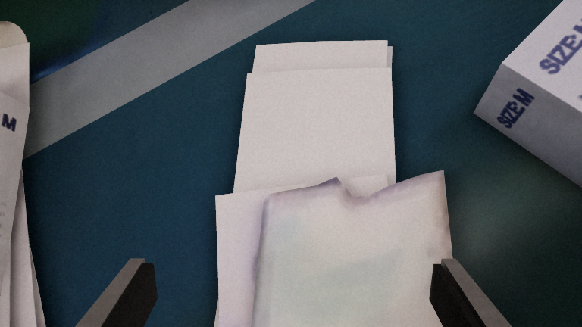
hand lateral shift for point x=375, y=288 ... Right 3.4 centimeters
in-hand camera vertical offset from the gripper axis to point x=200, y=324 ... Down 6.6 centimeters
point x=361, y=13 vertical alignment error from the gripper axis, hand camera ... Up 7.9 centimeters
L/R of point x=200, y=324 w.r.t. gripper ... Left
end effector advance needed to reach point x=361, y=13 ... 16.5 centimeters
point x=361, y=13 L/R of the jaws ... Right
sensor-to-point x=375, y=288 distance ... 16.5 centimeters
